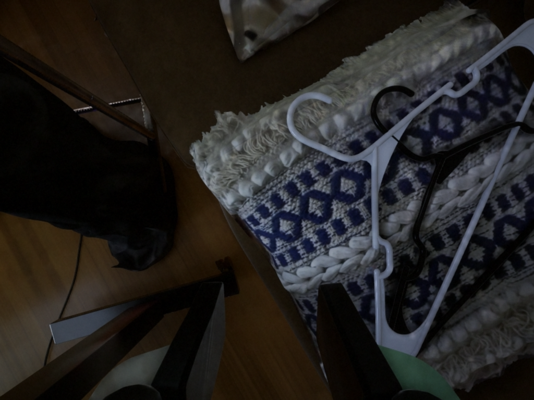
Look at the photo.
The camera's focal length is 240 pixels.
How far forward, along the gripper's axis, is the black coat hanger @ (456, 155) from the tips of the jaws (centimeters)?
19.6 centimeters ahead.
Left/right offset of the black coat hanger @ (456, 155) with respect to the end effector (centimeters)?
Around 20.5 centimeters right.
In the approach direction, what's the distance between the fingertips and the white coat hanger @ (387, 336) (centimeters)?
Something like 15.3 centimeters.
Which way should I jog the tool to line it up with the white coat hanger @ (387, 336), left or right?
That's right.
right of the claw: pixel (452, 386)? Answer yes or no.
Yes.
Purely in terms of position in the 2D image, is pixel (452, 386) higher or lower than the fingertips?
In the 2D image, pixel (452, 386) appears lower than the fingertips.
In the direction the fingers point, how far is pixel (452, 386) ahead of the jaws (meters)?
Approx. 0.155 meters.
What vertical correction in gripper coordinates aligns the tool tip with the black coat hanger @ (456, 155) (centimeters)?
Shift 4.5 centimeters up.
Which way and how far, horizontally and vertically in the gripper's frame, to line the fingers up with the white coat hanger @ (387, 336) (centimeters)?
Go 12.8 centimeters right and 14.5 centimeters down.
